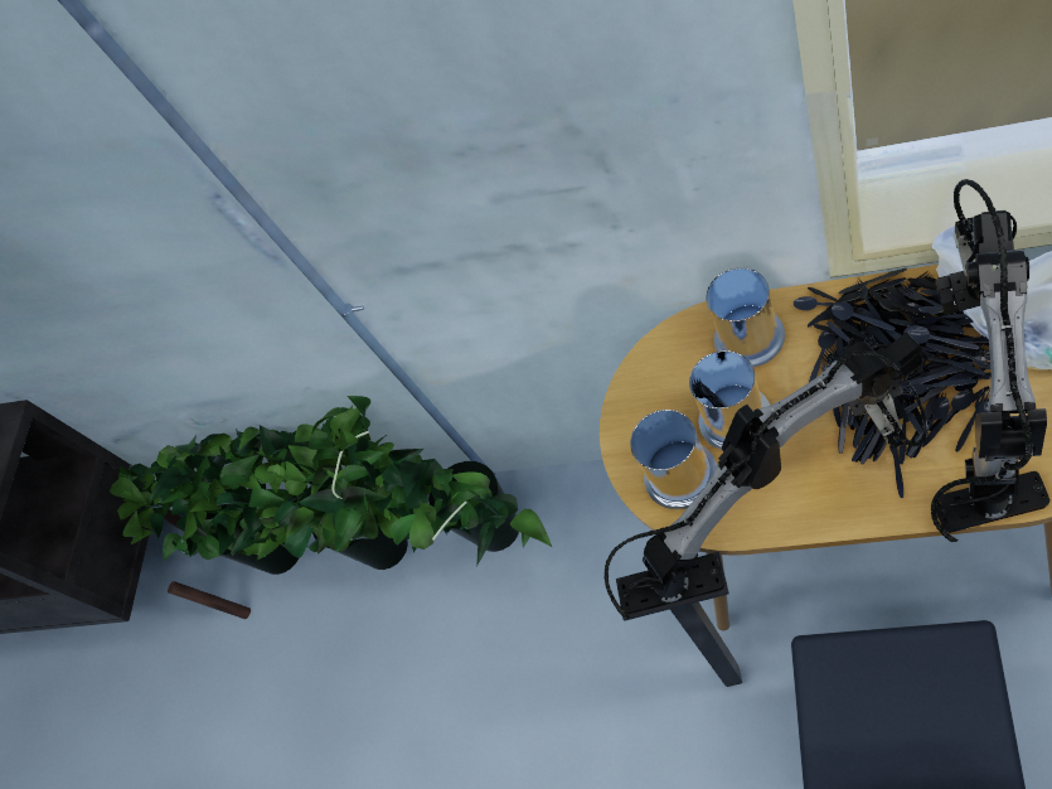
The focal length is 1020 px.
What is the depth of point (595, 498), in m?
2.943
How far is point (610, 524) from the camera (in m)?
2.892
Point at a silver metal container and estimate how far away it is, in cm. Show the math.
Pixel: (738, 316)
Endpoints: (714, 323), (773, 312)
Size in pixels = sqrt((773 - 714)^2 + (323 - 312)^2) = 60 px
True size: about 12.2 cm
Distance from the camera = focal length * true size / size in pixels = 1020 * 12.2 / 60 = 207.4 cm
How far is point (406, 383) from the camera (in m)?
2.541
